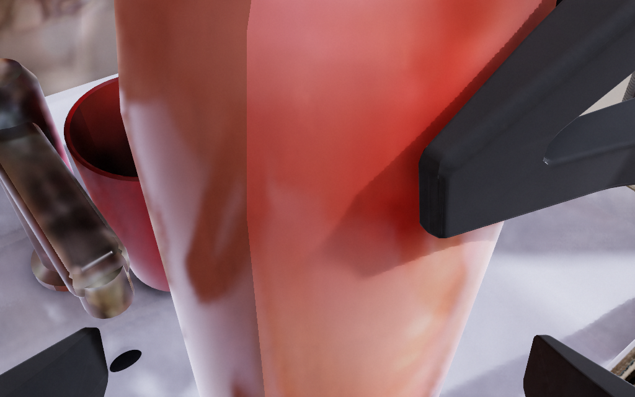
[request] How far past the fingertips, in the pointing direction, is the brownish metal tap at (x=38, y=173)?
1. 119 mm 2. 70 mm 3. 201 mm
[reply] 1
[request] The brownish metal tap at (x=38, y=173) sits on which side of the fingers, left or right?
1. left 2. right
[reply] 1
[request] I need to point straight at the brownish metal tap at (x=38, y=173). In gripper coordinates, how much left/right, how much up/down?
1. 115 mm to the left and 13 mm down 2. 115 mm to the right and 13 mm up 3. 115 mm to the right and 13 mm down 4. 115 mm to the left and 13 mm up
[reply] 1
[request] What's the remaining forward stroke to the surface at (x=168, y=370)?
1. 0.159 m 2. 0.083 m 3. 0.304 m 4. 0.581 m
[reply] 1
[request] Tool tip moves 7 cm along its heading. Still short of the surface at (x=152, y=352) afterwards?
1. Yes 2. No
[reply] 1
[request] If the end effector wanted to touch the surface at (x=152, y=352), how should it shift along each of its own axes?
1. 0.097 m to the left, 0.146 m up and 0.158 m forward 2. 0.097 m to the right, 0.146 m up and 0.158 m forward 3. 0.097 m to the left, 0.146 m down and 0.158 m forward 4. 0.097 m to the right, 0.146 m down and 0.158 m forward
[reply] 3
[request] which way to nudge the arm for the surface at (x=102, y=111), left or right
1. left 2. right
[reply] 1
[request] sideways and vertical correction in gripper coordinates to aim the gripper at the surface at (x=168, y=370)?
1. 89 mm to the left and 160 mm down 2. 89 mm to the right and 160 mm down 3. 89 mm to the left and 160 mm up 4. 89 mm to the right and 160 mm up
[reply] 1
